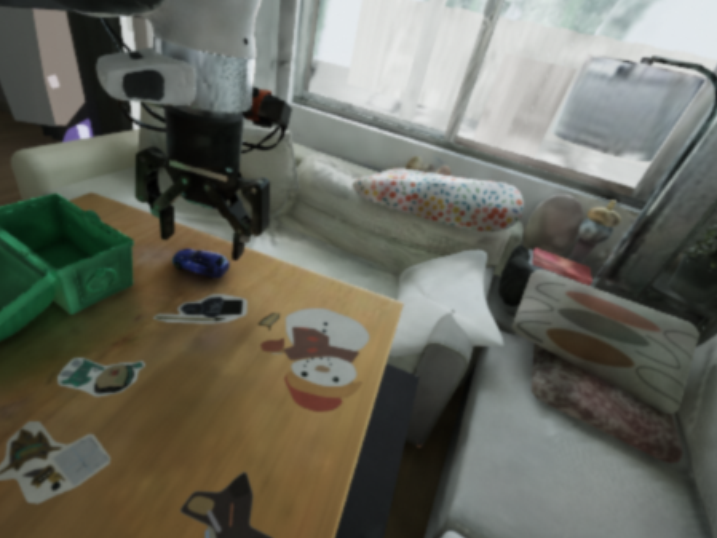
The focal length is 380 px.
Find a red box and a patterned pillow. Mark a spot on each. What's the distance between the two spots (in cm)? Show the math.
Red box: at (561, 269), depth ≈ 154.9 cm
Patterned pillow: at (412, 198), depth ≈ 156.0 cm
Gap across the image ≈ 67.5 cm
Depth gap = 156.0 − 154.9 = 1.1 cm
Distance = √(gap across the image² + depth gap²) = √(67.5² + 1.1²) = 67.5 cm
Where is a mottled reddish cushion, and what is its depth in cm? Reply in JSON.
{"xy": [628, 422], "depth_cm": 99.8}
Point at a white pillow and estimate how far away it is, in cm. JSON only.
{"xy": [423, 288], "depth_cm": 137.3}
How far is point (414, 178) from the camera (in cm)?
160.7
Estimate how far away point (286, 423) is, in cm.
32.4
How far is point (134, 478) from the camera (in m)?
0.269
